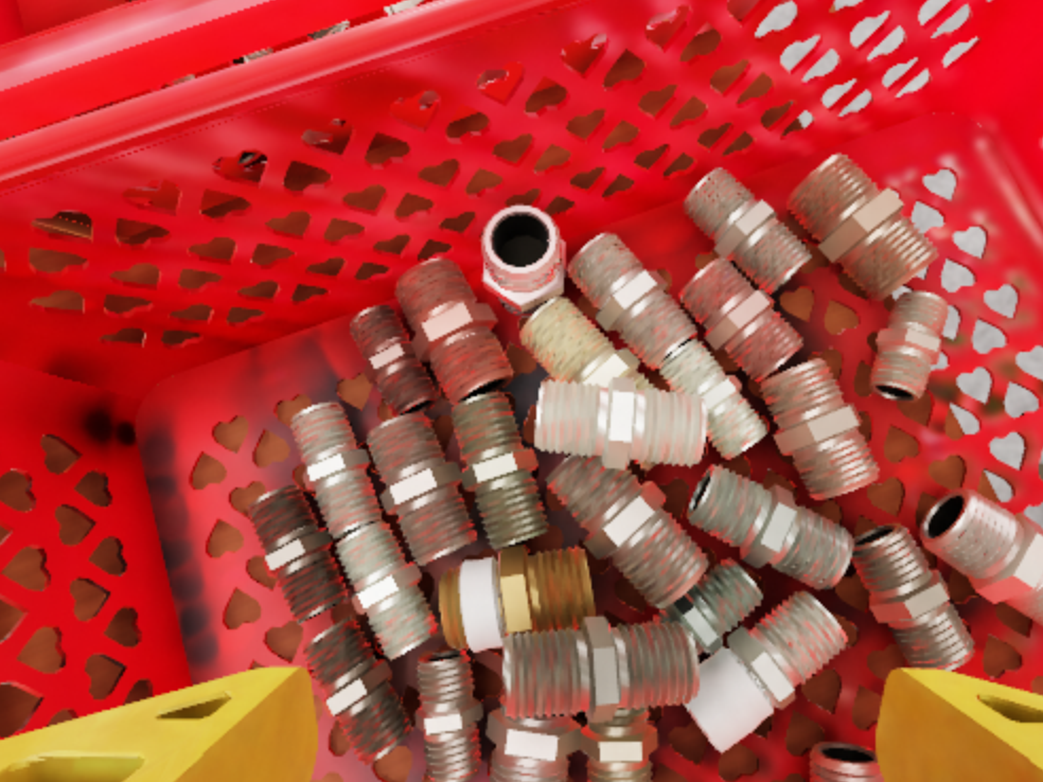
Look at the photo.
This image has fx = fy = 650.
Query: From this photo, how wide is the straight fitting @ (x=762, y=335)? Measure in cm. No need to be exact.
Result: 2
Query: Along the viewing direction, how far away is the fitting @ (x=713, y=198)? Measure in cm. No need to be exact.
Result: 20
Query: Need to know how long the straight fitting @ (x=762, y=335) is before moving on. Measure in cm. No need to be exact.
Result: 4
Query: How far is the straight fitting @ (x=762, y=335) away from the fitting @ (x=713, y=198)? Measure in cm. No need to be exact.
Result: 5
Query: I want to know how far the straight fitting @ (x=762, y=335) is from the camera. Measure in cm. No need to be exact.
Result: 19
